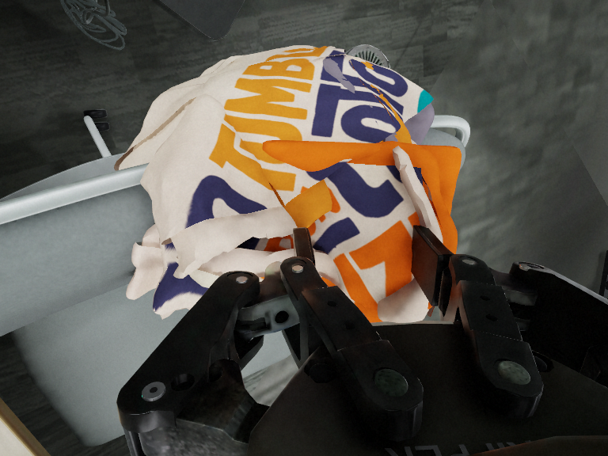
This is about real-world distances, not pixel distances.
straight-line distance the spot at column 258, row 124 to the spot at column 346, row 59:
0.069 meters
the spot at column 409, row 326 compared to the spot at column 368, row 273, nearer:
the spot at column 409, row 326
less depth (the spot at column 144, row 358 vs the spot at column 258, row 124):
the spot at column 258, row 124
